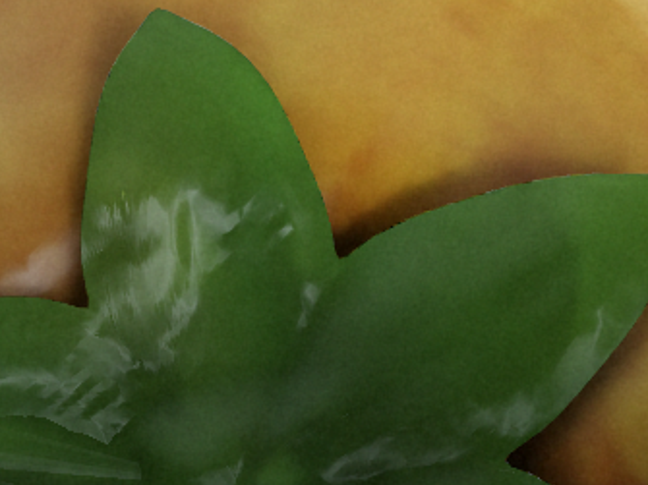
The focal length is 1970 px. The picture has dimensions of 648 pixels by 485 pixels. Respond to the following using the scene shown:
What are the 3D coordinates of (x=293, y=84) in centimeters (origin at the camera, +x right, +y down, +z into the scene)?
(-0.1, -0.7, 9.4)

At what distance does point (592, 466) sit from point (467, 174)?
0.59 inches

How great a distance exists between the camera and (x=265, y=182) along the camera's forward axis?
0.092 metres

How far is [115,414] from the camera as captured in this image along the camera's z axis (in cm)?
9.4

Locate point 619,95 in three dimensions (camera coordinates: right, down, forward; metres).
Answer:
(0.015, -0.007, 0.099)

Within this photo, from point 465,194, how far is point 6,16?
2.3 cm

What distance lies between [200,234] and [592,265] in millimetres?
18

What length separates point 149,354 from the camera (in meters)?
0.093

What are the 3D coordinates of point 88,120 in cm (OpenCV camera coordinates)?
(-1.1, -0.6, 9.2)

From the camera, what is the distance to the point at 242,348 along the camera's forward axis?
0.307ft

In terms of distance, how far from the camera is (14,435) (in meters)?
0.093

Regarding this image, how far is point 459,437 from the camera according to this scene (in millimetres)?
92

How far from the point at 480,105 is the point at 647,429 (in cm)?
1.8

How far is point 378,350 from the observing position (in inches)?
3.64

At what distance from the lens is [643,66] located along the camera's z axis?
0.335 feet

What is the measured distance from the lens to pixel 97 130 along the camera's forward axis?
0.297 feet
